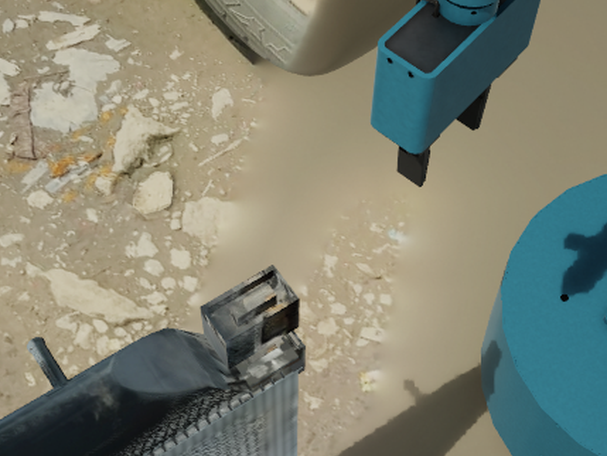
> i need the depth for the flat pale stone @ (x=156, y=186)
2.20 meters.
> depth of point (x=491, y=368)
1.86 meters.
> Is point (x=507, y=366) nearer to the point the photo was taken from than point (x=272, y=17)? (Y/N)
Y.
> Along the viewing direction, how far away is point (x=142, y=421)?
0.88 meters.
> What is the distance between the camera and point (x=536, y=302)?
1.78 meters.
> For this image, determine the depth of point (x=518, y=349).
1.74 meters.
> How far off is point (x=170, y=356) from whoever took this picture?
0.91 meters.
